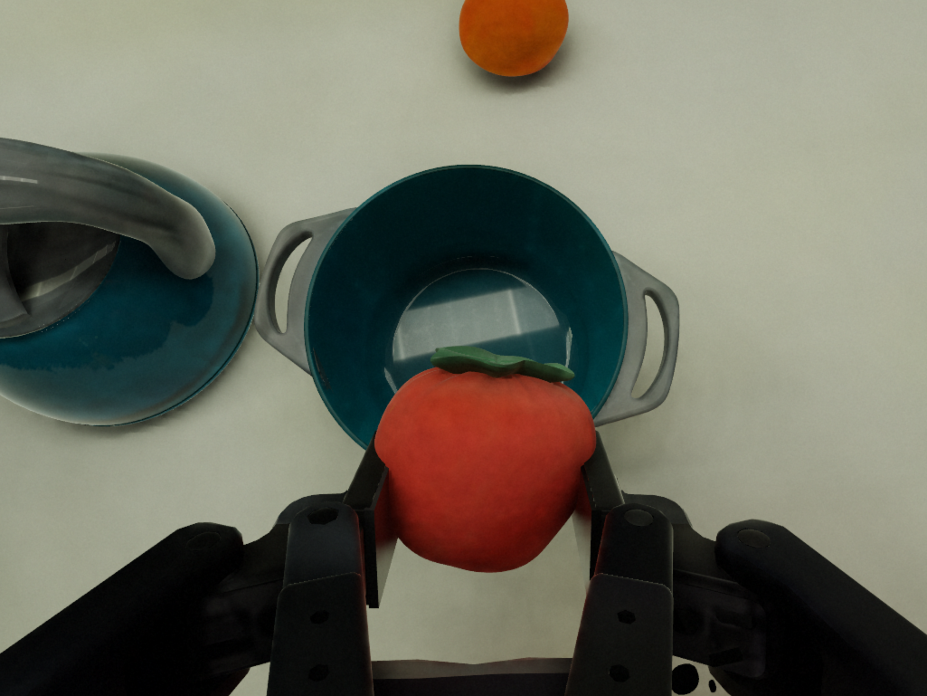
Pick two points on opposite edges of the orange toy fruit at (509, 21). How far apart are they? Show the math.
Physical size ≈ 5.5 cm
Edge pixels: (462, 5), (563, 39)
Size in pixels = √((563 − 462)² + (39 − 5)²) = 107 px
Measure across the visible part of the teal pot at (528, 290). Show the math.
Physical size ≈ 14.4 cm
Edge pixels: (254, 323), (663, 282)
Size in pixels = √((663 − 254)² + (323 − 282)²) = 411 px
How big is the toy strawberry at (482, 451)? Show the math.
Physical size ≈ 4.8 cm
Edge pixels: (460, 568), (502, 355)
Size in pixels = √((502 − 460)² + (568 − 355)²) = 217 px
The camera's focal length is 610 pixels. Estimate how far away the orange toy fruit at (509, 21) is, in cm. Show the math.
Distance from the camera = focal length × physical size / size in pixels = 610 × 5.5 / 107 = 31.4 cm
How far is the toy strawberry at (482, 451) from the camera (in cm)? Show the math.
Distance from the camera = focal length × physical size / size in pixels = 610 × 4.8 / 217 = 13.5 cm
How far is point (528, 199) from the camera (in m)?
0.24
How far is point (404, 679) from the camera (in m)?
0.08
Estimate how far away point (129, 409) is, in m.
0.26
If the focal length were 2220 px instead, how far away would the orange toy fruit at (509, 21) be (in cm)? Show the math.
Distance from the camera = focal length × physical size / size in pixels = 2220 × 5.5 / 107 = 114.1 cm
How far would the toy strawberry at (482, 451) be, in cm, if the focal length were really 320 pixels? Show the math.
Distance from the camera = focal length × physical size / size in pixels = 320 × 4.8 / 217 = 7.1 cm
